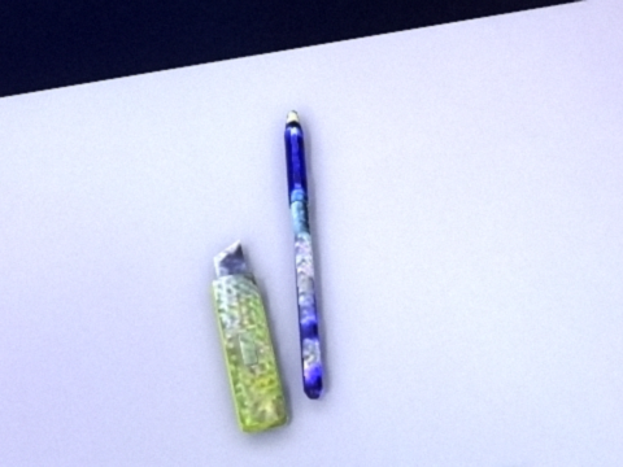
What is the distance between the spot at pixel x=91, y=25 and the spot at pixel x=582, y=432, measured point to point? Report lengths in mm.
329 millimeters

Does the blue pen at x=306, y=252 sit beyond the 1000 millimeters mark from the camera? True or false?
false

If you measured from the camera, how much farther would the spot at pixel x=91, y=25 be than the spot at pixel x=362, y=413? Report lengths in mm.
136 millimeters

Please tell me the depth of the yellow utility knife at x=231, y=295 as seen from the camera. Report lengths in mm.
583 millimeters

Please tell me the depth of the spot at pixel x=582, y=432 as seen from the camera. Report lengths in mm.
548 millimeters

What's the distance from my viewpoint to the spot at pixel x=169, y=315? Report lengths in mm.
588 millimeters

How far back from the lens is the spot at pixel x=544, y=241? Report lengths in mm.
603 millimeters

